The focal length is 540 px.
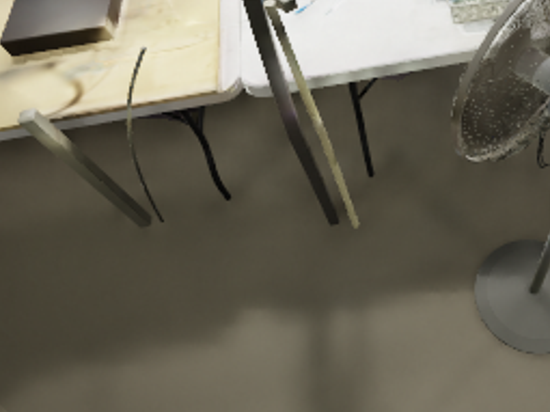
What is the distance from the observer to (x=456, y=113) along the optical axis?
84.4 cm

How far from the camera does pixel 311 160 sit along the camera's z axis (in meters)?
1.61

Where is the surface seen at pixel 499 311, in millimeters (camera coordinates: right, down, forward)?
(715, 344, 1657)

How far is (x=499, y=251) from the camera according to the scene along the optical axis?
175.5 centimetres

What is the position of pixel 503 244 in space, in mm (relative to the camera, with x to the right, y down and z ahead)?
(786, 142, 1766)

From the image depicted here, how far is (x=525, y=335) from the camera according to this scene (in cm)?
160.4

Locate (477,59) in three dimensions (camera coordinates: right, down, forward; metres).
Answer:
(0.310, -0.224, 0.771)

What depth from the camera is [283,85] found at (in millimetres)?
1312

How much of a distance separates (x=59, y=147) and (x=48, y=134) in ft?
0.18

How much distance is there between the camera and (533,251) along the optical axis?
5.602ft

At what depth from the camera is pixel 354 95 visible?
1759mm

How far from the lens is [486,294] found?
169.7cm

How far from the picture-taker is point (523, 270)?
1681mm
